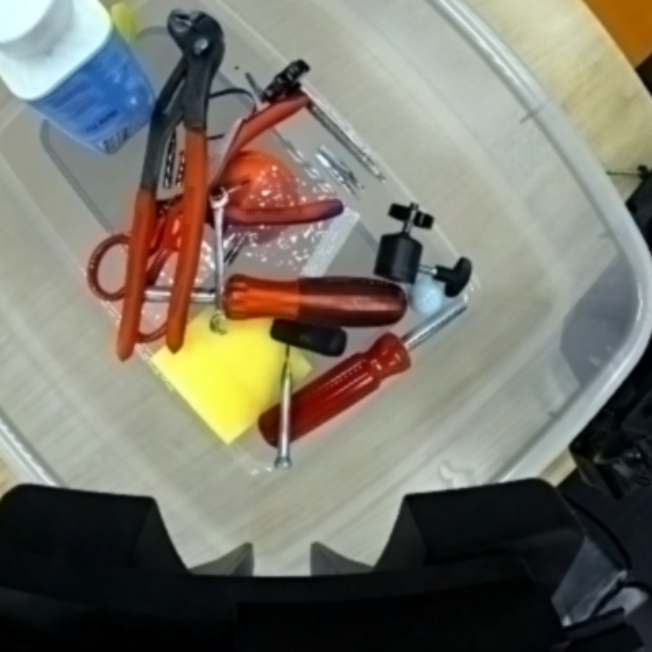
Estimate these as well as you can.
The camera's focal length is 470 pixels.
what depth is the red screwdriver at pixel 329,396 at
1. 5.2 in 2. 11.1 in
2
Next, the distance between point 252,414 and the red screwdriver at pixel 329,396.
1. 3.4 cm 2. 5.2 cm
2
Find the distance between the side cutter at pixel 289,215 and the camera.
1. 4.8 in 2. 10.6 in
2
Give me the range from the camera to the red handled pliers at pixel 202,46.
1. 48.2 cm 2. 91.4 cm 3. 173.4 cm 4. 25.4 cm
4
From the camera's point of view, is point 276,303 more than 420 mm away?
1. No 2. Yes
1
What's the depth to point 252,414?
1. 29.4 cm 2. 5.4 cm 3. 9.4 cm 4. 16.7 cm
1
